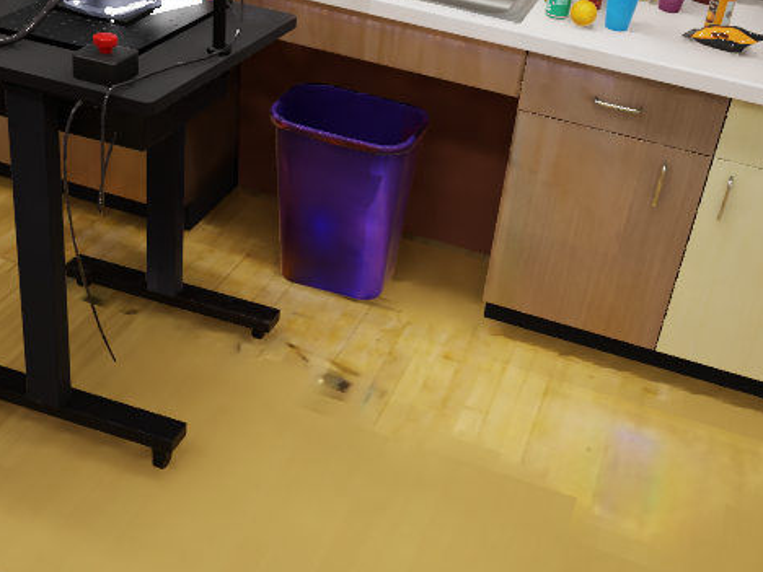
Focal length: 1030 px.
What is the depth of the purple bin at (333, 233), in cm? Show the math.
Actual span ~ 55.1 cm
Edge pixels: (309, 286), (355, 91)
Apparent span = sqrt((355 - 309)**2 + (286 - 91)**2) = 200 px
Distance = focal length * actual span / apparent span = 1030 * 55.1 / 200 = 283.8 cm
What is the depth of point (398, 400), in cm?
251.5
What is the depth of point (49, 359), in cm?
214.8
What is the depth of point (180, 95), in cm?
185.1
